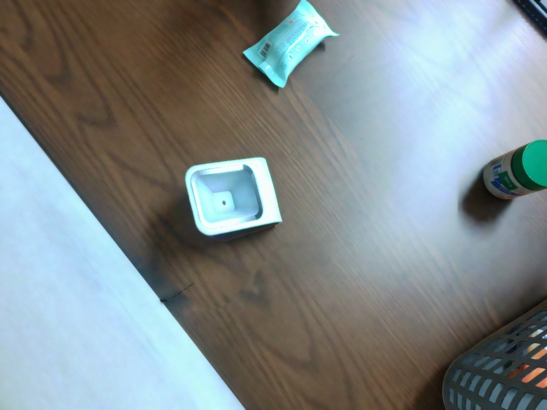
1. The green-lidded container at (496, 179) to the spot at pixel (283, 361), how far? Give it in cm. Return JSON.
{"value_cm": 39.5}
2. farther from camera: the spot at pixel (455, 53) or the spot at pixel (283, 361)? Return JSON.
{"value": "spot at pixel (455, 53)"}
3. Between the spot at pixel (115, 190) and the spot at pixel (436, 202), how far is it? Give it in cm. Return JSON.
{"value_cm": 46.5}
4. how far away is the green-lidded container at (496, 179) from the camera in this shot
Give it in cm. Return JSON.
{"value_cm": 54.7}
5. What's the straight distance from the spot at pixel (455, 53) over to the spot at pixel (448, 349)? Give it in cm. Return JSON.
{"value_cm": 45.8}
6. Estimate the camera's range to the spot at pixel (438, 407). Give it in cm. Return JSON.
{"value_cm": 51.8}
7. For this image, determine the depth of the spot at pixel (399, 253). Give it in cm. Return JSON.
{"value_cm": 55.1}
